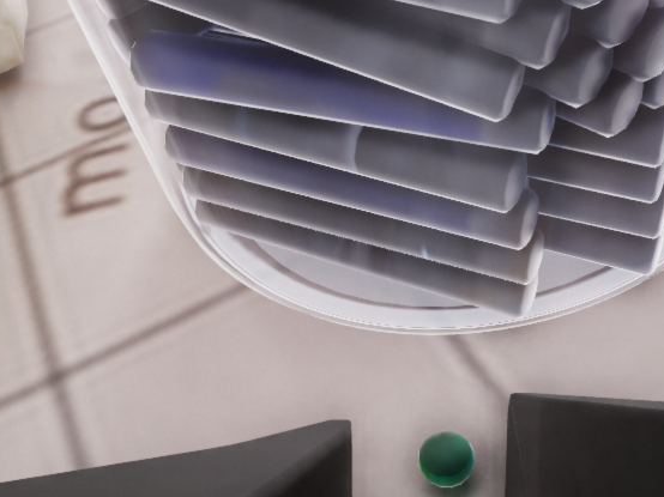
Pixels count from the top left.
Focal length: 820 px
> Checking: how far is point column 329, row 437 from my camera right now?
~6.2 cm
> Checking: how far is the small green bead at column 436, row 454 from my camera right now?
~9.1 cm
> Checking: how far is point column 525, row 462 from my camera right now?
~7.7 cm
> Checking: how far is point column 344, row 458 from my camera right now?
~7.0 cm
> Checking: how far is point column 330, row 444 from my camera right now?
~5.9 cm
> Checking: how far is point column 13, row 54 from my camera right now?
~16.7 cm
